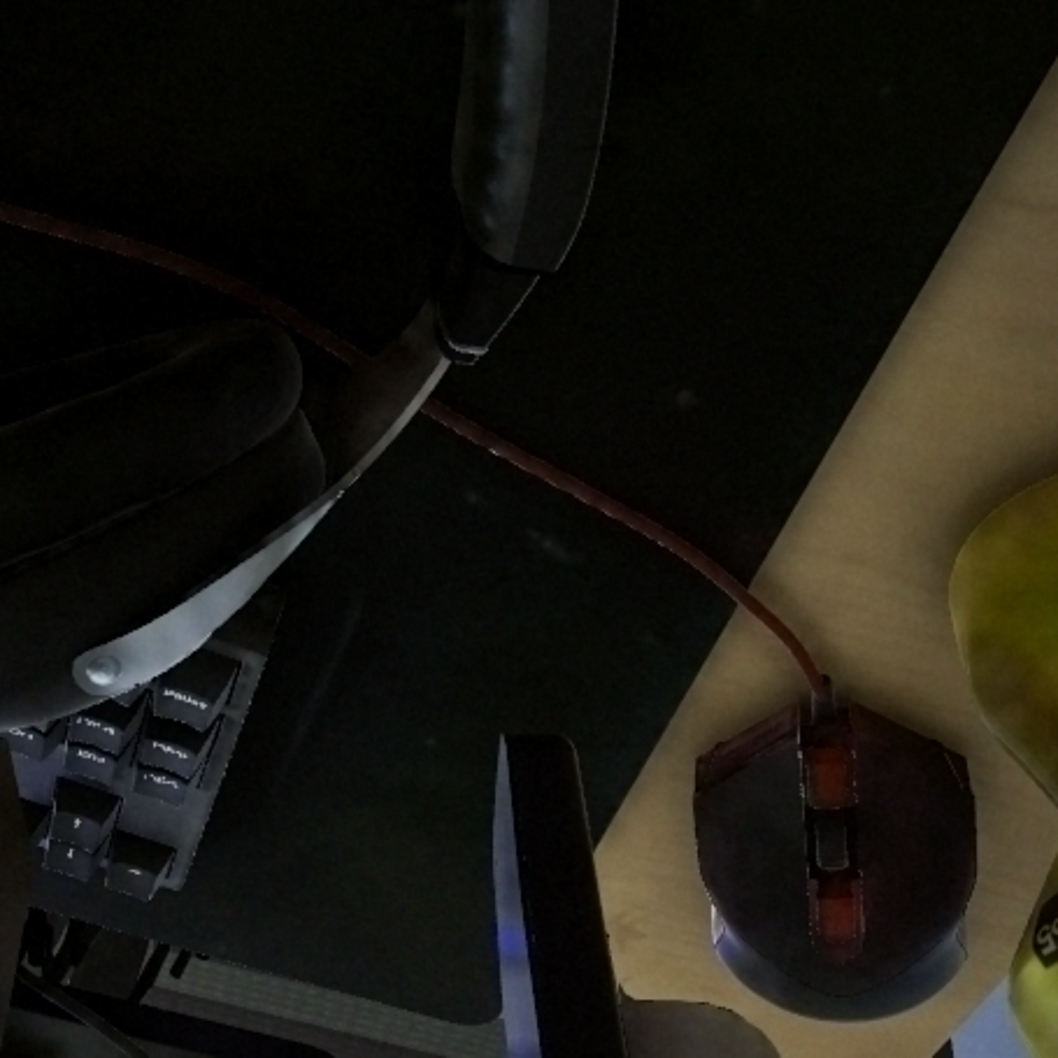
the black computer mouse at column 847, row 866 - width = 66 mm
